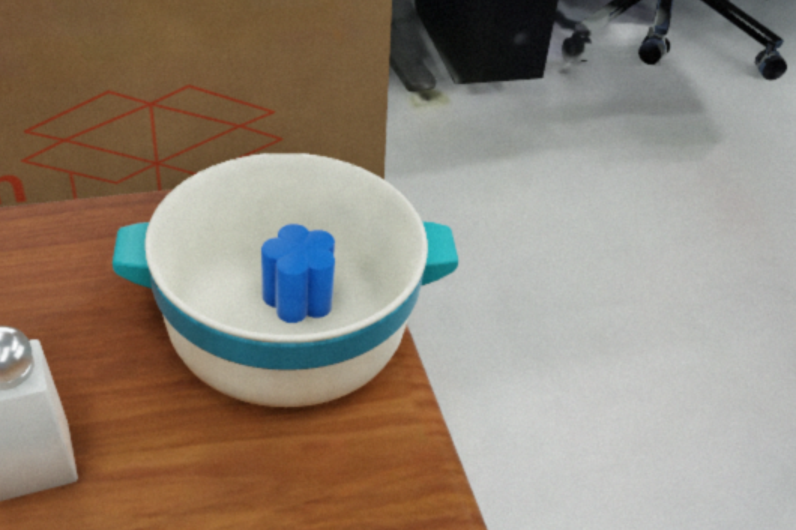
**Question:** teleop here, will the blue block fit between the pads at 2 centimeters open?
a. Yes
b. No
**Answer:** b.

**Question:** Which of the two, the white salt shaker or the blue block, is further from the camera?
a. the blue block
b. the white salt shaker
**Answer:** a.

